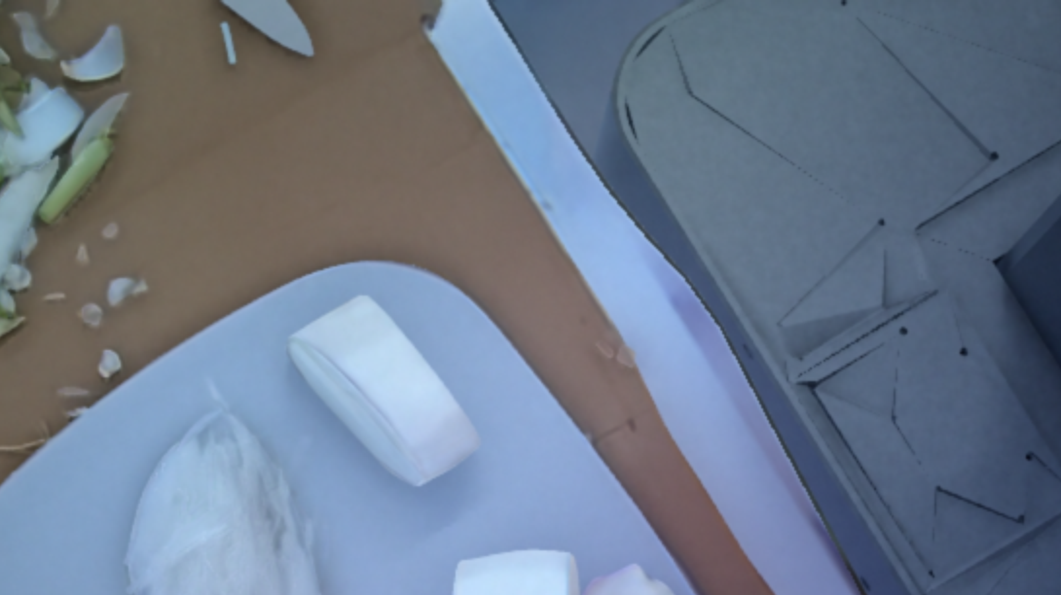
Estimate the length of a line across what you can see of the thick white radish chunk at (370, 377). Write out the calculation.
True size ≈ 6.5 cm
Edges: (320, 316), (448, 470)
Size in pixels = √((448 - 320)² + (470 - 316)²) = 200 px
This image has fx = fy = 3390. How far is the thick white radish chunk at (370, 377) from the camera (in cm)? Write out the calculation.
Depth = focal length · true size / size in pixels = 3390 · 6.5 / 200 = 110.2 cm
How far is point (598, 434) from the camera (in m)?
1.149
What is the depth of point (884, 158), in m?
1.667
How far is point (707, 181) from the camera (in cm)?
166.1
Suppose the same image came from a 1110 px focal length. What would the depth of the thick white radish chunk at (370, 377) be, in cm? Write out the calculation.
Depth = focal length · true size / size in pixels = 1110 · 6.5 / 200 = 36.1 cm
